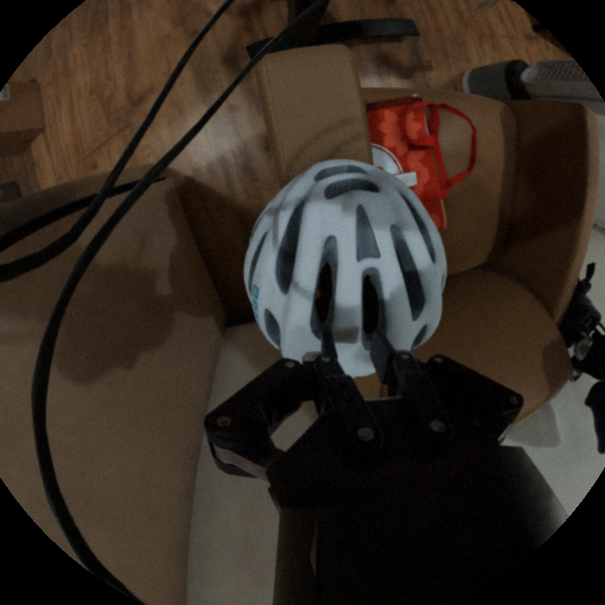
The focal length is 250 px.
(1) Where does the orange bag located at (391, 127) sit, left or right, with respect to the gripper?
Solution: Right
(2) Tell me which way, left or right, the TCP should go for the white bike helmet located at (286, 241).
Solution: Left
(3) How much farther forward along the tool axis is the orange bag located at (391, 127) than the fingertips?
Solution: 278 mm
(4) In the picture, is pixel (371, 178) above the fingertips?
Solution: Yep
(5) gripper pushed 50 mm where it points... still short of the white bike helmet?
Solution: Nope
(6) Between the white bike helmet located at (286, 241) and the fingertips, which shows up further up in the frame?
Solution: The white bike helmet located at (286, 241)
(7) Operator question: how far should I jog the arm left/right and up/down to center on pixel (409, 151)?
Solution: Right 172 mm, then up 243 mm
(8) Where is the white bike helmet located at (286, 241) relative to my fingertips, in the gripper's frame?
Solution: Left 46 mm, then up 69 mm, then forward 31 mm
